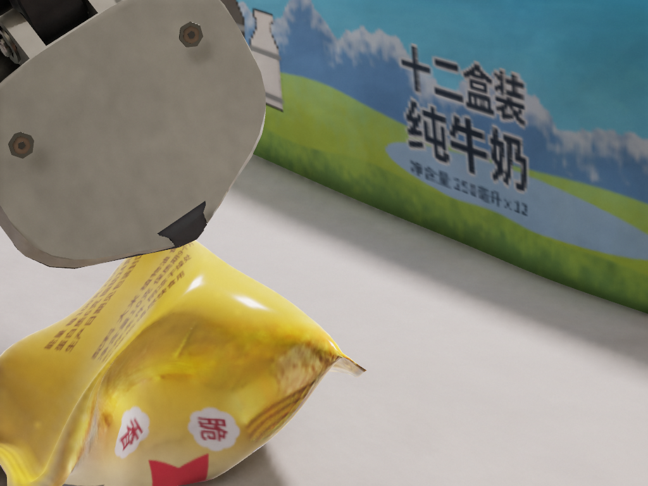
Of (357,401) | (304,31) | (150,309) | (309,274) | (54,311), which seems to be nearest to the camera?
(150,309)

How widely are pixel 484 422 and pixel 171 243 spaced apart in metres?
0.13

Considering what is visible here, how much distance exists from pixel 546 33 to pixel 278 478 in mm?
196

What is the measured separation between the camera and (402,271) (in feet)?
1.89

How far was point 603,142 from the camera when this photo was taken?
1.792ft

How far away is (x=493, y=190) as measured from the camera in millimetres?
595

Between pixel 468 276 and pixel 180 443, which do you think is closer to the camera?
pixel 180 443

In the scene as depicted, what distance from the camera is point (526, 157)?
1.888 ft

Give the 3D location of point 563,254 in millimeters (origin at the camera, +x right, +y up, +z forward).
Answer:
(77, -4, 574)

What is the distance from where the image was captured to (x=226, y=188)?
0.36 meters

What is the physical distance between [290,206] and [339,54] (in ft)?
0.19

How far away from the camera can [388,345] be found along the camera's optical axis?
1.633 ft

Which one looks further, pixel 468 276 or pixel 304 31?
pixel 304 31

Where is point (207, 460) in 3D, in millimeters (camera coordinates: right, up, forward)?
(-27, -50, 410)

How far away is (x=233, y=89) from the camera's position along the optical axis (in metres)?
0.36

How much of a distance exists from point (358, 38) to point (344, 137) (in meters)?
0.04

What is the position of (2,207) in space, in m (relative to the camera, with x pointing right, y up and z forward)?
(-0.061, 0.007, 0.339)

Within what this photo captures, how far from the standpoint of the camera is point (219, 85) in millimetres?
354

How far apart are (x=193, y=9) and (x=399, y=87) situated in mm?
279

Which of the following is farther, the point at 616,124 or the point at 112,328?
the point at 616,124

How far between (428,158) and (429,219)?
23 mm

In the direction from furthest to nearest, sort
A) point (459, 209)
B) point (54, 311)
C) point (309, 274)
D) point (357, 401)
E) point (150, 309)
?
point (459, 209) > point (309, 274) > point (54, 311) > point (357, 401) > point (150, 309)

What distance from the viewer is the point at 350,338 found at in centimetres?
50.1
